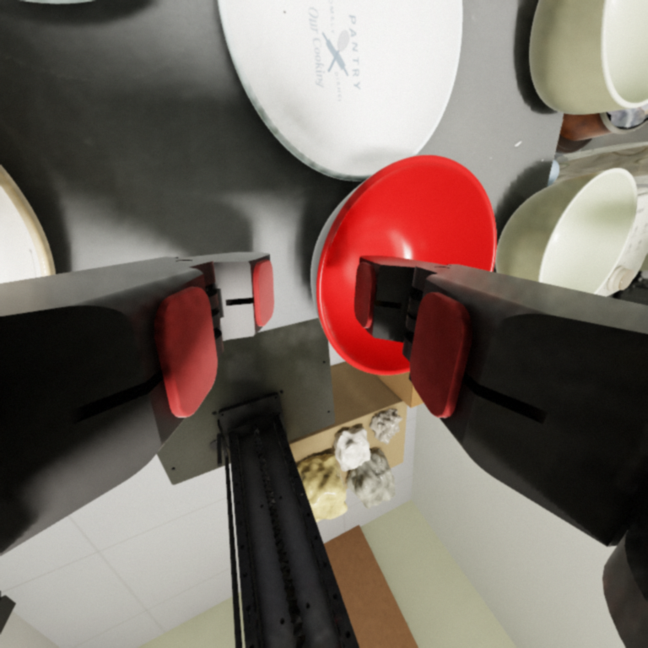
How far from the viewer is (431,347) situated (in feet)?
0.25

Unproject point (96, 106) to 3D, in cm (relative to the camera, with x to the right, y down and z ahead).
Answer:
(-13.8, -13.2, 15.5)

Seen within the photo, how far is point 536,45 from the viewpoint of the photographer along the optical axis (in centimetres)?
22.2

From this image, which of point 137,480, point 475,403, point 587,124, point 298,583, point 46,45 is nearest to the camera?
point 475,403

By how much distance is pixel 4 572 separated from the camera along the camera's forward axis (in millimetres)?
1044

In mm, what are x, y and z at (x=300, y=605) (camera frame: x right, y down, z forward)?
(-36, 432, 392)

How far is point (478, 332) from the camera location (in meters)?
0.06

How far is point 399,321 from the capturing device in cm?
12.7

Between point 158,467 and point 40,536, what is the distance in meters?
0.49

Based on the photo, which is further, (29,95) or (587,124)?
(587,124)

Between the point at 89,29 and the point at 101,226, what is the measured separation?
0.11 metres

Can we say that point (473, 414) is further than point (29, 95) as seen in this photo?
No

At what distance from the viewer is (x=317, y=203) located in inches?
8.81

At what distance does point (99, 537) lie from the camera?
115.1 cm

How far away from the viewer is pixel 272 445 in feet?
2.19

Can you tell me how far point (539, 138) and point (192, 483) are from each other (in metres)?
1.63

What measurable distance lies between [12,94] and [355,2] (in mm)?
221
